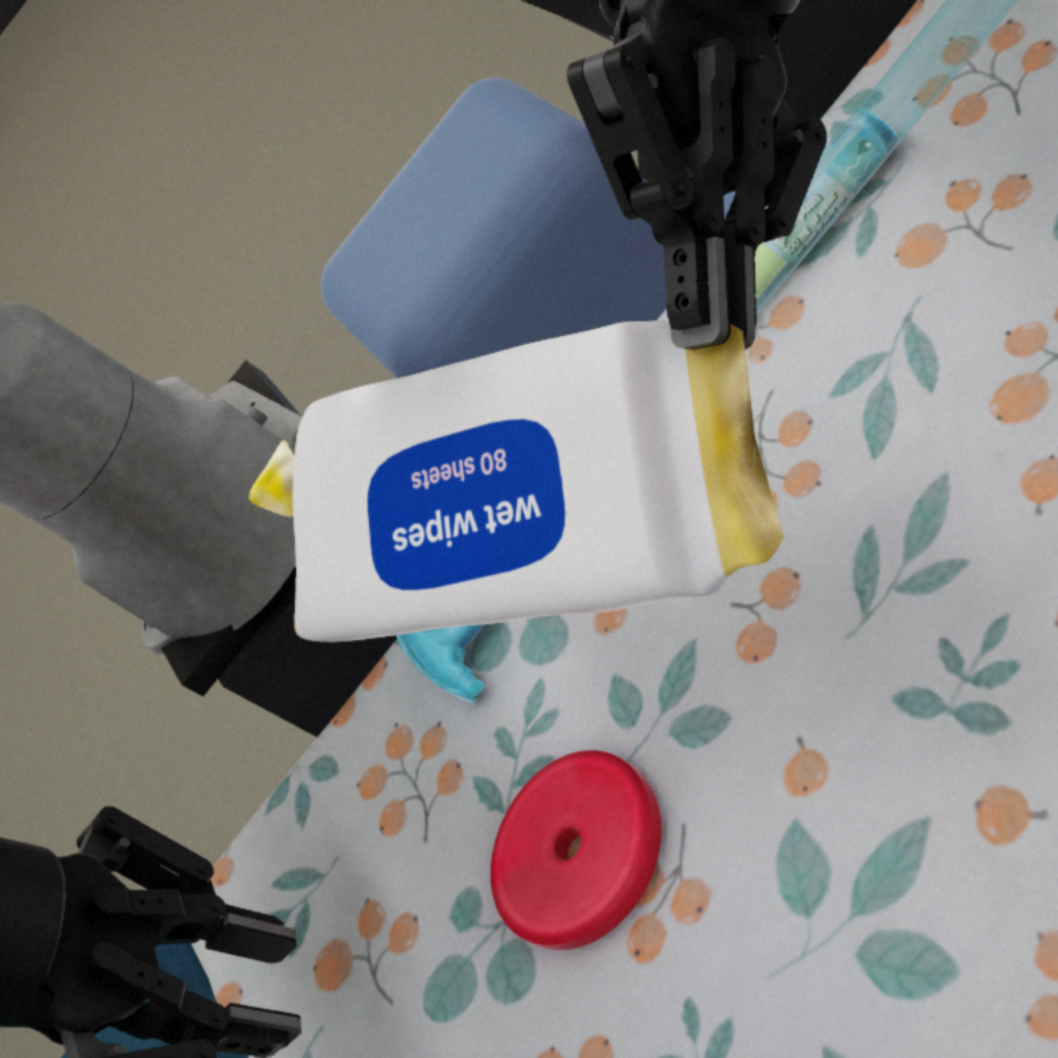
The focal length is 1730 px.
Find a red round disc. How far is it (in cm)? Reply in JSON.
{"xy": [530, 894], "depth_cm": 83.2}
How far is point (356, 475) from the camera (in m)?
0.702
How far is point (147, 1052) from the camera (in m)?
0.717
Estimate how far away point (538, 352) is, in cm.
65.4
